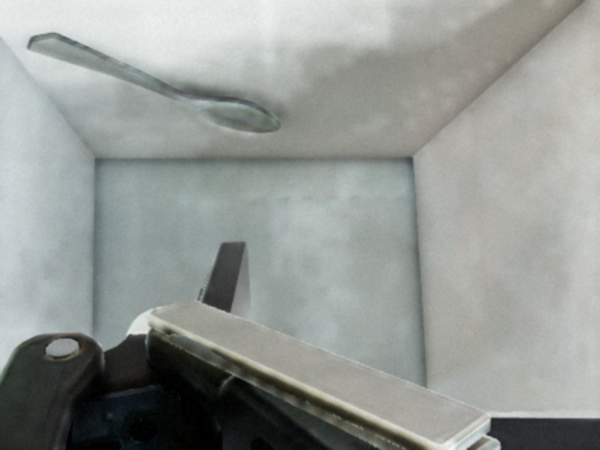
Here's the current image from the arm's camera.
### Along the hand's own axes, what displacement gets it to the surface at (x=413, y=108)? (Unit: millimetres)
right by 33 mm, down by 12 mm, forward by 233 mm

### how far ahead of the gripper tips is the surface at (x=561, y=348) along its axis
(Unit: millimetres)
about 92 mm

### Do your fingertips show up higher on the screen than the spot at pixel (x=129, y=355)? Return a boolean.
true

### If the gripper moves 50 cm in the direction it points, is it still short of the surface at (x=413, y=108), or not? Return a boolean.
false

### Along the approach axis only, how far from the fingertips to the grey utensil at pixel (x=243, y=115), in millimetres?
about 223 mm

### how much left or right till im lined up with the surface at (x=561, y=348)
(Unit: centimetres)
right by 8.2 cm

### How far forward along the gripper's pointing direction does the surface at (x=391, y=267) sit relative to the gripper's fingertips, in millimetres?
about 289 mm

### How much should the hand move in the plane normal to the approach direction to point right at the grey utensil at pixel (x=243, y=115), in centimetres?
left by 6.7 cm, down by 1.4 cm

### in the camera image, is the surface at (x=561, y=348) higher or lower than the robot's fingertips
lower

